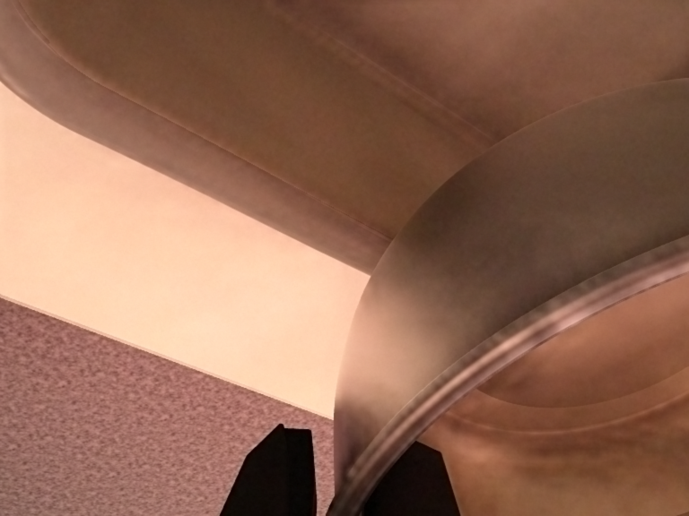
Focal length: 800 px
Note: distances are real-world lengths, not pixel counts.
pixel (422, 91)–pixel (263, 458) distance	14.5 cm
real distance pixel (14, 399) to pixel (598, 184)	115.4 cm
closer: pixel (5, 469) or pixel (487, 319)	pixel (487, 319)
